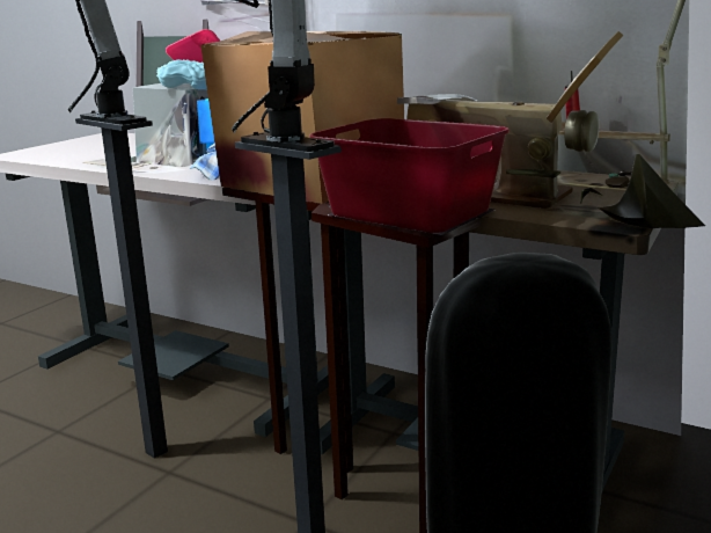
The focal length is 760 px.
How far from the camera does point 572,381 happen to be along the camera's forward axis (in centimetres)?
128.1

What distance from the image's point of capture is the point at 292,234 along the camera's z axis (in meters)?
1.50

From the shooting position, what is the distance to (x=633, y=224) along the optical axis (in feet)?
4.99

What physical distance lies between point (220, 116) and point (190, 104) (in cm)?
37.5

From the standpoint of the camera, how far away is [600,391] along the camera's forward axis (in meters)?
1.37

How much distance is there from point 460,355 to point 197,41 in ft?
4.87

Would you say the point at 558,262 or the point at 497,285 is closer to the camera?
the point at 497,285

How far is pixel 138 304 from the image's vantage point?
2001mm

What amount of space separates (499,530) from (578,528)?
16.7 centimetres

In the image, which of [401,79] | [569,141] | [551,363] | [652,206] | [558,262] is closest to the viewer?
[551,363]

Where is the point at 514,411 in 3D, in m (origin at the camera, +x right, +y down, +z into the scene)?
(0.264, 0.241, 1.262)

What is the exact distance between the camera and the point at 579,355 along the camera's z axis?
1274mm

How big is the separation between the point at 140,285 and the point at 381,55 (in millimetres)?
857

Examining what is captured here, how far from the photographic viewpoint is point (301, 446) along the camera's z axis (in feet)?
5.45

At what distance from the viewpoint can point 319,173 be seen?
5.746ft

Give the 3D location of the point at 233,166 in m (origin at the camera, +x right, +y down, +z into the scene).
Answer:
(-0.308, -0.253, 1.917)

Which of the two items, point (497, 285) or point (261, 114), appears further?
point (261, 114)
